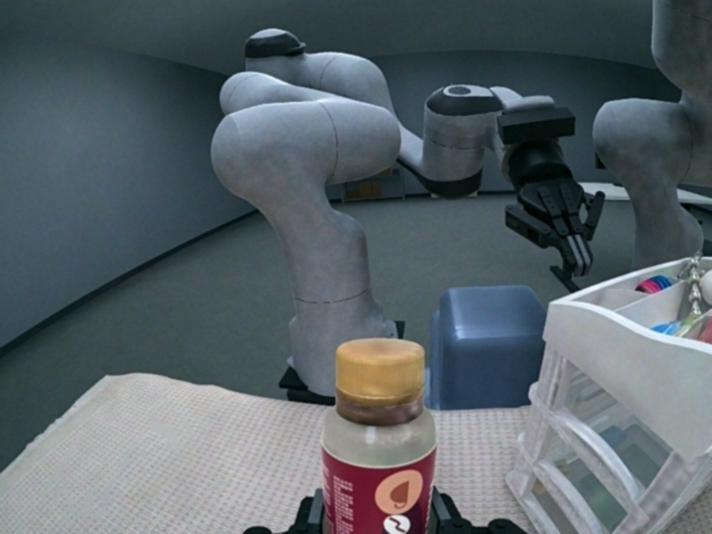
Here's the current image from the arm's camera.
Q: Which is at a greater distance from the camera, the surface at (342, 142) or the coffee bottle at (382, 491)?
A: the surface at (342, 142)
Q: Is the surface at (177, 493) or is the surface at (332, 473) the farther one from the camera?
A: the surface at (177, 493)
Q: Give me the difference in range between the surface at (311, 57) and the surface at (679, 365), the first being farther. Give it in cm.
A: 46.7 cm
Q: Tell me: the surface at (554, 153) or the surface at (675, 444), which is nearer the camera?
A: the surface at (675, 444)
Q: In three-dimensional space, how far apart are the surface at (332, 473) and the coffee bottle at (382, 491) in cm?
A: 2.3 cm
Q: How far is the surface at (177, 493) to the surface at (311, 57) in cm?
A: 72.9 cm
